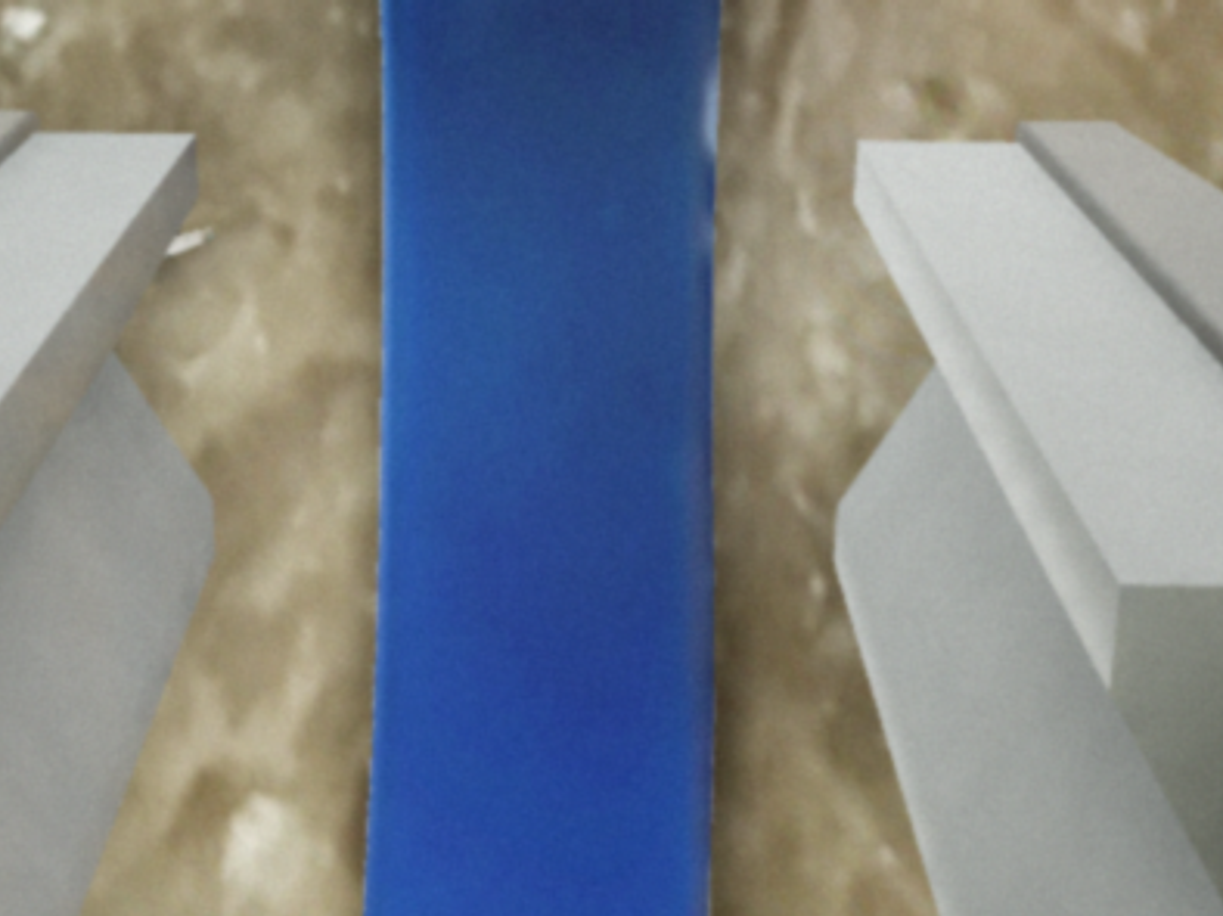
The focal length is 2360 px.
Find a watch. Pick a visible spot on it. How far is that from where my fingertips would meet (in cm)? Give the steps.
Where the fingertips would meet: at (525, 358), depth ≈ 11.3 cm
Watch: at (544, 290), depth ≈ 12.5 cm
Ahead = object depth − fingertip depth = 12.5 − 11.3 = 1.2 cm
Right of the fingertips ≈ 0.1 cm
Down from the fingertips ≈ -0.5 cm
Distance = √(ahead² + right² + down²) = √(1.2² + 0.1² + (-0.5)²) = 1.3 cm
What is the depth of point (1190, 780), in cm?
6.0
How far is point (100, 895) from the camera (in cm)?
12.3
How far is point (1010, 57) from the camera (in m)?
0.130
